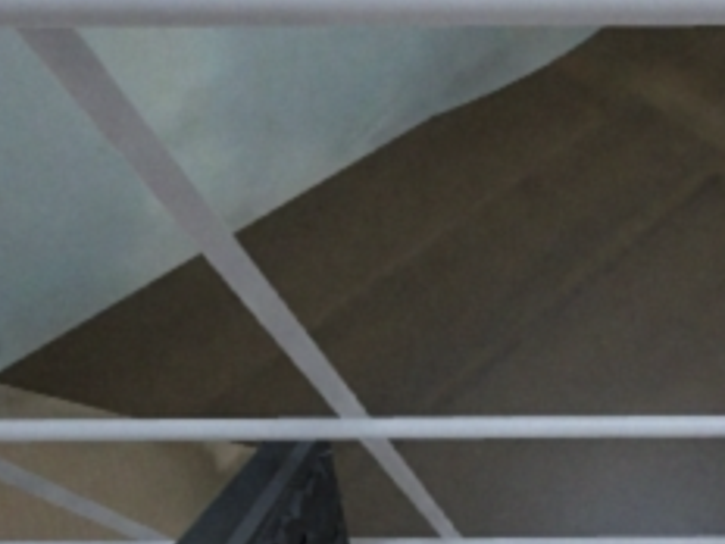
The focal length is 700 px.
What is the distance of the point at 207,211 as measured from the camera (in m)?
0.05

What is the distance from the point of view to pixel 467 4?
3.1 centimetres

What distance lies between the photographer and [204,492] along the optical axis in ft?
0.80

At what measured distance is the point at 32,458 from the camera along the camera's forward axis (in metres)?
0.19

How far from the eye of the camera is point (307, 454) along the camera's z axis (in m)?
0.09

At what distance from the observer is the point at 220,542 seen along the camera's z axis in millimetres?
80
